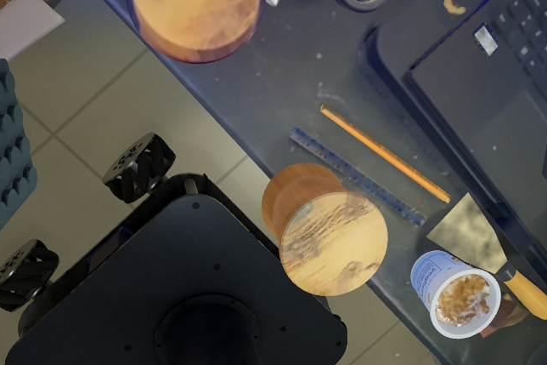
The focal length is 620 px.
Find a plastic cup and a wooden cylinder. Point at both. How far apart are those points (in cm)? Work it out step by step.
Plastic cup: pixel (453, 283), depth ≈ 60.4 cm
Wooden cylinder: pixel (311, 239), depth ≈ 49.7 cm
Gap across the image ≈ 14.9 cm
Depth gap = 60.4 - 49.7 = 10.7 cm
Distance = √(gap across the image² + depth gap²) = √(14.9² + 10.7²) = 18.3 cm
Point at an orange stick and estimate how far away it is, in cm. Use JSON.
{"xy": [446, 200], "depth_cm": 63.7}
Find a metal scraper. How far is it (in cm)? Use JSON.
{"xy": [454, 236], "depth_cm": 65.8}
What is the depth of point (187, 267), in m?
1.097
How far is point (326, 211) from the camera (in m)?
0.492
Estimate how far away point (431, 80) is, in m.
0.570
